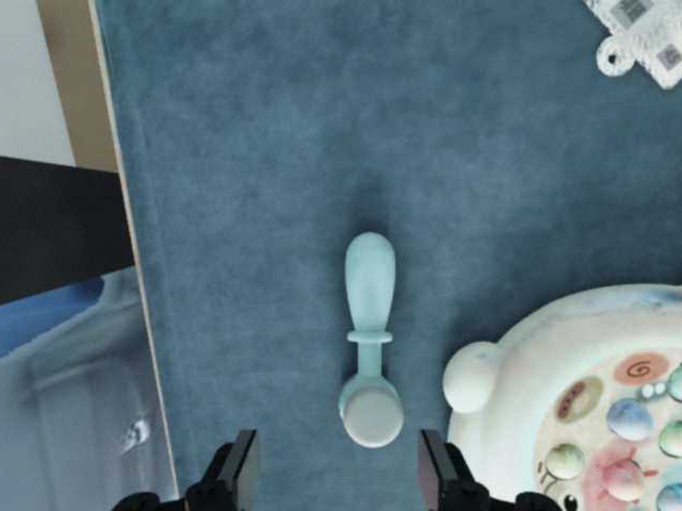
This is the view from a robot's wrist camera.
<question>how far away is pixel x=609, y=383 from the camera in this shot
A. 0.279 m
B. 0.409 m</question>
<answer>A. 0.279 m</answer>
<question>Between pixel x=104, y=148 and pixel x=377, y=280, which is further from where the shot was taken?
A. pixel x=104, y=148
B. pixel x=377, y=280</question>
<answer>A. pixel x=104, y=148</answer>
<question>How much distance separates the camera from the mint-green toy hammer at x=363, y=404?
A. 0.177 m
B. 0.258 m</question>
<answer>B. 0.258 m</answer>
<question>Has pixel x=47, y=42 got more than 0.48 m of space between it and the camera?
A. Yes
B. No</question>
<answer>A. Yes</answer>
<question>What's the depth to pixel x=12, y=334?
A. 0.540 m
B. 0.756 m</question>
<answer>A. 0.540 m</answer>
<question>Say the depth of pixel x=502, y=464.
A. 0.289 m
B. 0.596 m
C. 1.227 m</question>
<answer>A. 0.289 m</answer>
